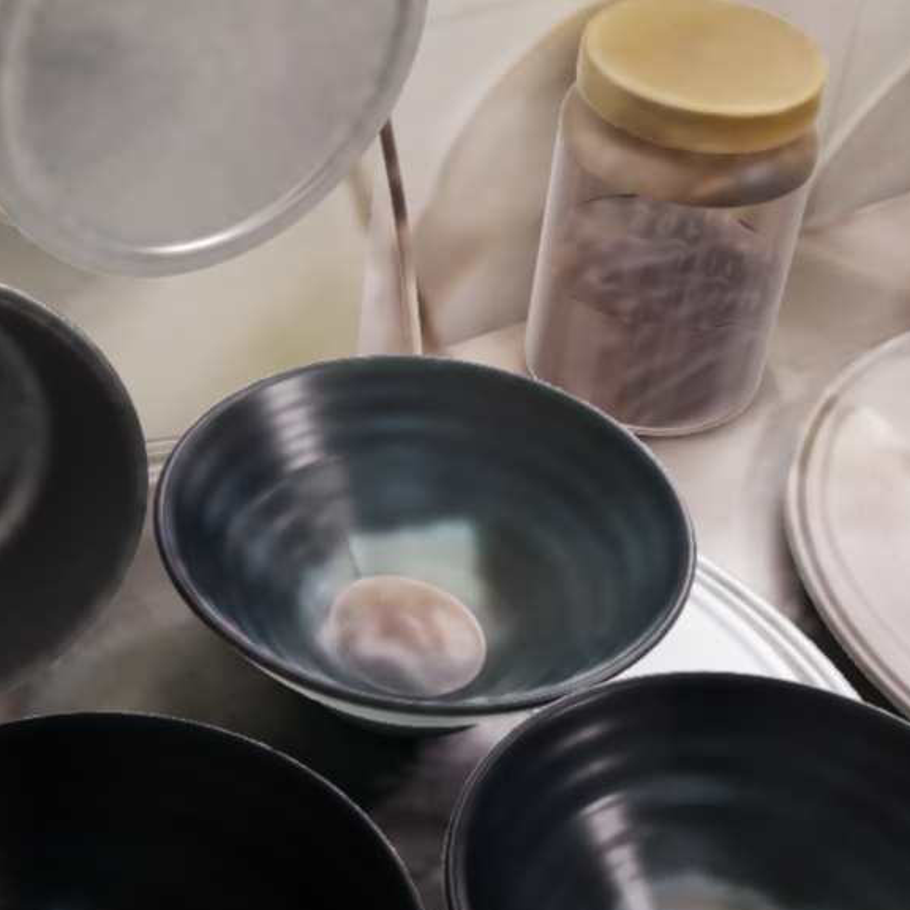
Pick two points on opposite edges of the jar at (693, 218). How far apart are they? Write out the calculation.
True size ≈ 11.6 cm
Edges: (550, 182), (794, 244)
Apparent size = √((794 − 550)² + (244 − 182)²) = 252 px
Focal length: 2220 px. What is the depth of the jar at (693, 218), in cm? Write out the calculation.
Distance = focal length × true size / apparent size = 2220 × 11.6 / 252 = 102.2 cm
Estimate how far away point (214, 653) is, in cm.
80.3
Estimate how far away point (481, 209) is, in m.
1.066
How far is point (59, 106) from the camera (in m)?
0.803
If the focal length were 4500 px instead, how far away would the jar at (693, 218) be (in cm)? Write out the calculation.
Distance = focal length × true size / apparent size = 4500 × 11.6 / 252 = 207.1 cm
